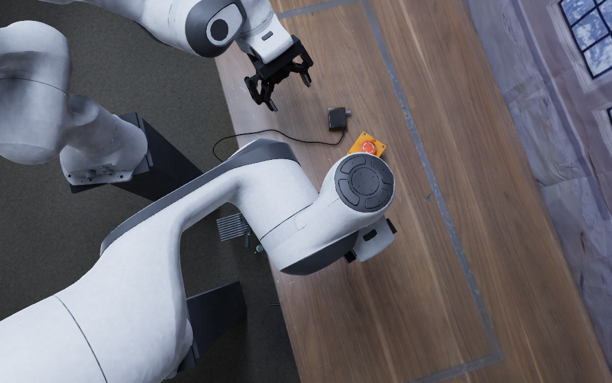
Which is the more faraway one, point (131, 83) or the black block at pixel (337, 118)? Point (131, 83)
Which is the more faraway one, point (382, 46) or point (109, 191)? Point (109, 191)
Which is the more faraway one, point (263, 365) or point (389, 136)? Point (263, 365)
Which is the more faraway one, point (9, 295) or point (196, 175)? Point (9, 295)
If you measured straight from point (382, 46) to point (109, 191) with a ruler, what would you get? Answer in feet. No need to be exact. 5 feet
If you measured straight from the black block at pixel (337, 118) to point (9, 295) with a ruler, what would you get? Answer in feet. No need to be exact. 6 feet
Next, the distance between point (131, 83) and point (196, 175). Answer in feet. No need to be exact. 3 feet
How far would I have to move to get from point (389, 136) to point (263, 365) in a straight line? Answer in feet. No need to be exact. 4 feet
